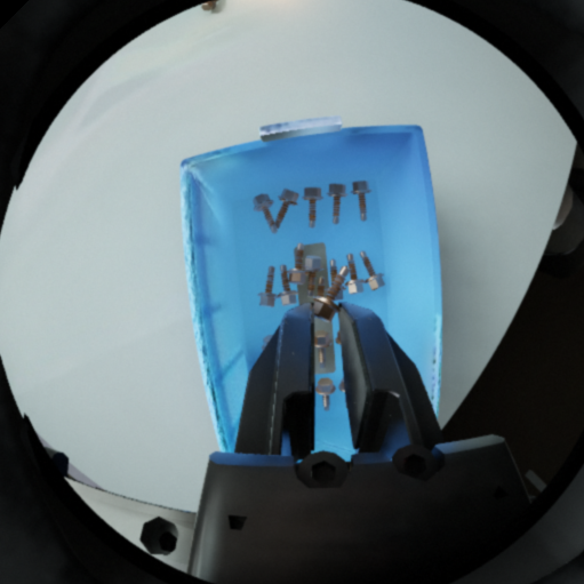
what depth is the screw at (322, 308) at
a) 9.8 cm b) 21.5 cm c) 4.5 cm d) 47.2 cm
a
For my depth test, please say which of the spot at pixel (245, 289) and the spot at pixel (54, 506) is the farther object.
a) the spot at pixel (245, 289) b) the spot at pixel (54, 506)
a
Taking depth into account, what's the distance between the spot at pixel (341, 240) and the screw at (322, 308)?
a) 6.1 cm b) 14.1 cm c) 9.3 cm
a
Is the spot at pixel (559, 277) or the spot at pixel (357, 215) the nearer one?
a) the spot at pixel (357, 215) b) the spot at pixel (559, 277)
a
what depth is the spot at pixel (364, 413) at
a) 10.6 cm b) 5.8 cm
b
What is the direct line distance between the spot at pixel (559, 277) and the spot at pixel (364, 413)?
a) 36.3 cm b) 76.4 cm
a
